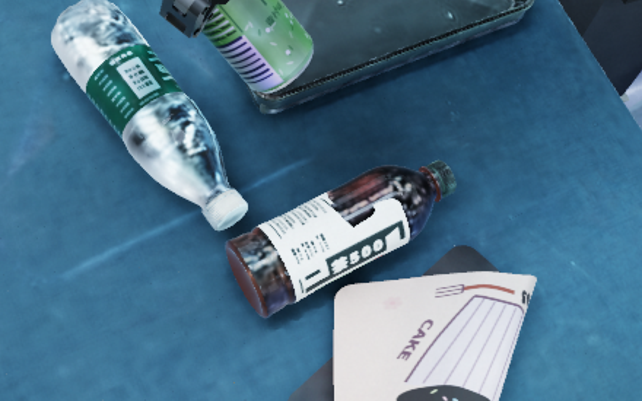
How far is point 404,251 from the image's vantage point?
843mm

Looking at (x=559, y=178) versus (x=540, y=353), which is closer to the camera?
(x=540, y=353)

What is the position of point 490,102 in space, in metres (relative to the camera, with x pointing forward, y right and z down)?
(0.907, 0.153, -0.088)

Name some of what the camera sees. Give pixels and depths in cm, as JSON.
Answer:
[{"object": "pink folded card", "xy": [450, 322], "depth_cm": 77.8}, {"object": "dark brown bottle", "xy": [257, 257], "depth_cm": 75.8}, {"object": "clear plastic bottle", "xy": [151, 111], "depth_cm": 79.7}]

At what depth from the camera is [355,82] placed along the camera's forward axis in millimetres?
895

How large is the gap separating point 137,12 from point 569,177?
1.353 feet

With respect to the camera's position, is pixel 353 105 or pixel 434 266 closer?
pixel 434 266

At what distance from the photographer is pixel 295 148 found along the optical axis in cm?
87.0

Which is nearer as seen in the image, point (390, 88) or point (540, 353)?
point (540, 353)

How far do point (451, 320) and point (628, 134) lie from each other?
0.27 meters

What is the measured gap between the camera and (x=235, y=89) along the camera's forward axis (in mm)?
887

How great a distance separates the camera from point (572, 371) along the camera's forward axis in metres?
0.82

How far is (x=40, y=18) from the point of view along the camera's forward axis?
0.90 metres

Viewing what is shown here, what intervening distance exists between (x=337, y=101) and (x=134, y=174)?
0.19 metres

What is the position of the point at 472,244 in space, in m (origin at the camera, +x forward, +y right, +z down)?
(0.851, 0.127, 0.037)

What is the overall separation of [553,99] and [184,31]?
41.1 centimetres

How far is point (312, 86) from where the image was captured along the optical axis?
85.5cm

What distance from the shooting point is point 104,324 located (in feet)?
2.60
